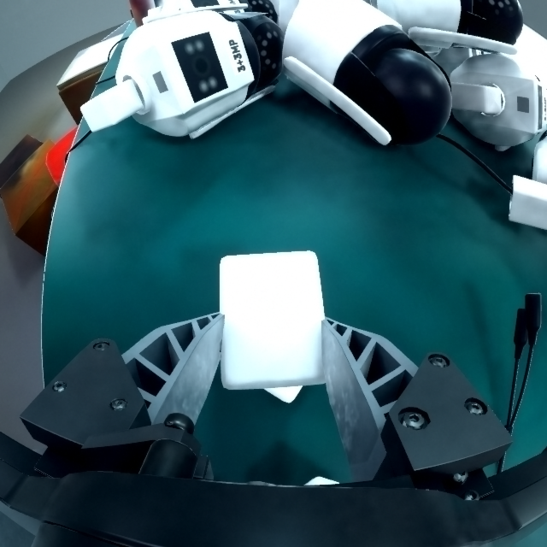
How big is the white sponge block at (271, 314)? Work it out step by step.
True span ≈ 5.5 cm
Edges: (271, 253), (273, 387)
Apparent span = √((273 − 271)² + (387 − 253)²) = 134 px
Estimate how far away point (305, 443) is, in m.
0.148
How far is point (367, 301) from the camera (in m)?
0.182
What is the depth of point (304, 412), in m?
0.156
